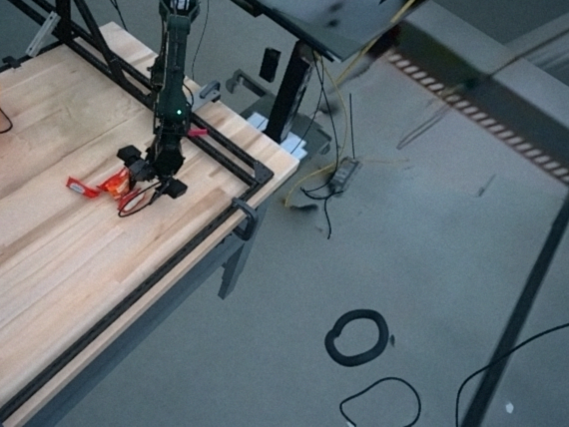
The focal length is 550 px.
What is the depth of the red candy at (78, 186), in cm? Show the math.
Physical size: about 8.2 cm
Opposite edges: (67, 181), (98, 196)
Size in pixels = sqrt((98 - 67)^2 + (196 - 181)^2) = 34 px
Depth = focal length * physical size / size in pixels = 550 * 8.2 / 34 = 132.6 cm
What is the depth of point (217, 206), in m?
1.402
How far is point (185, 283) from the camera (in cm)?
154.6
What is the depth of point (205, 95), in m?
1.579
